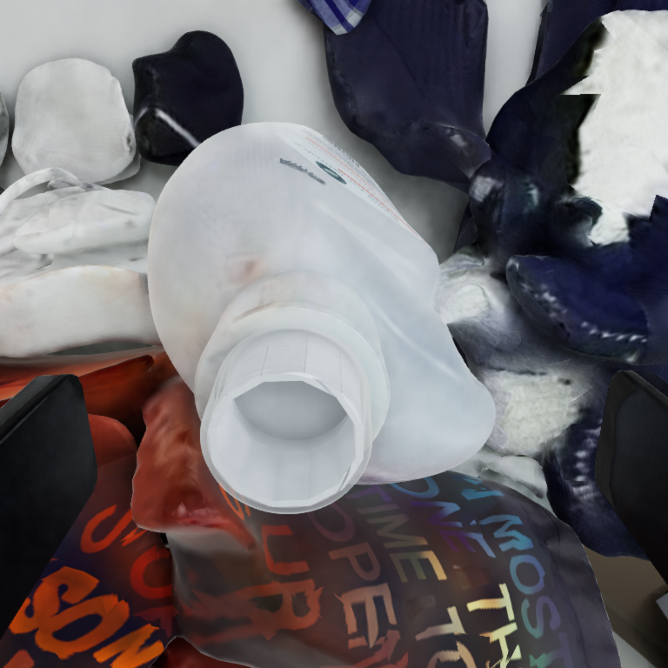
[request] In which direction and by how much should the end effector translate sideways to align with the laundry detergent jug at <244, 243> (centimetres)? Reply in plain English.
[reply] For the laundry detergent jug at <244, 243>: 3.2 centimeters left.
[request] How far do I shift left or right to line up with the smooth navy garment at <395, 94> (centimetres)? Reply in plain English.
[reply] For the smooth navy garment at <395, 94>: 3.6 centimeters right.
[request] to reach the black sock at <184, 80> the gripper should move how much each direction in its frame
[centimetres] Reply in plain English.
[reply] The black sock at <184, 80> is 9.3 centimeters left, 6.9 centimeters up and 28.7 centimeters forward.
[request] In the direction the fingers point, how far is the smooth navy garment at <395, 94> ahead of the jaws (centimetres)? Reply in plain English.
[reply] 28.3 centimeters ahead.
[request] How far must the jaws travel forward to reach the level of pixel <123, 403> (centimetres)? Reply in plain English.
[reply] Pixel <123, 403>: 14.4 centimeters.
[request] Estimate the vertical offset, in the tool frame, from the end-effector axis to the laundry detergent jug at <244, 243>. [centimetres] Reply in plain English.
[reply] Jog 0.7 centimeters up.
[request] Would a move to the left bring the gripper in line with pixel <123, 403>? (Y/N)
[reply] Y
